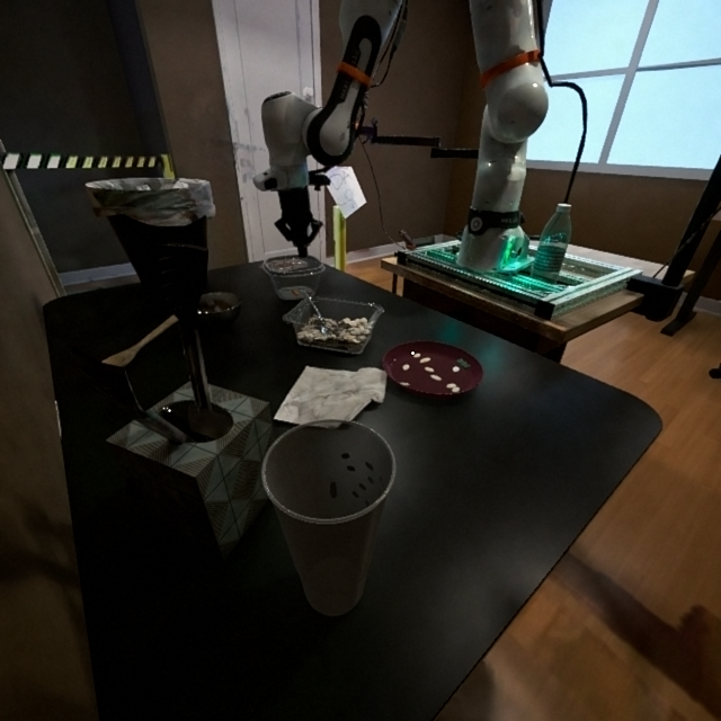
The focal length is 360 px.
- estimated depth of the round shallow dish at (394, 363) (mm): 717
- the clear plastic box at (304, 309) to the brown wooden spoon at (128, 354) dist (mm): 358
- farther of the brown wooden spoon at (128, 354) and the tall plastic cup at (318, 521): brown wooden spoon
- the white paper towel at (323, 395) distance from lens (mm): 611
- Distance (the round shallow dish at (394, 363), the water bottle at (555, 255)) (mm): 501
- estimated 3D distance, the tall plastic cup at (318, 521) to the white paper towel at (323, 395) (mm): 387
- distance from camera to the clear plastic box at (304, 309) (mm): 799
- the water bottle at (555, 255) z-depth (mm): 870
